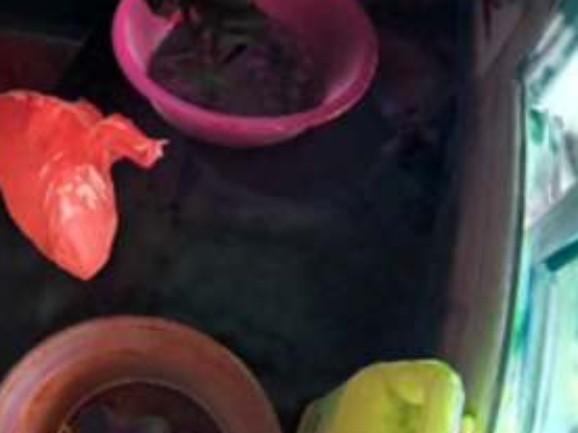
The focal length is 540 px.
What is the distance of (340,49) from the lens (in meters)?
0.749

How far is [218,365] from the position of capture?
439mm

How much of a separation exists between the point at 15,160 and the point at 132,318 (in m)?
0.232

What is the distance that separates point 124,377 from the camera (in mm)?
499

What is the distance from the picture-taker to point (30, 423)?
16.31 inches

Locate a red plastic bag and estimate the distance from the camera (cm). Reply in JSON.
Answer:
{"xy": [74, 206], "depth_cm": 52.3}

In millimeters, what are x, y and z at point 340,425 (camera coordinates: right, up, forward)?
(41, -156, 384)

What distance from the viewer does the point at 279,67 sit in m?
0.752

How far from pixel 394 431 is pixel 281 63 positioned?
554 millimetres

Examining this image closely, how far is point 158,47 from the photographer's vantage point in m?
0.760

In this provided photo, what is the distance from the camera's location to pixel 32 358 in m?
0.408

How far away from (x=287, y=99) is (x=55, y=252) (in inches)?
14.78

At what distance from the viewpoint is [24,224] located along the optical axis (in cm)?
51.9

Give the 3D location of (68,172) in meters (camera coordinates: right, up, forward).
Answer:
(-0.232, 0.050, 0.537)

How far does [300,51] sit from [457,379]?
1.848ft
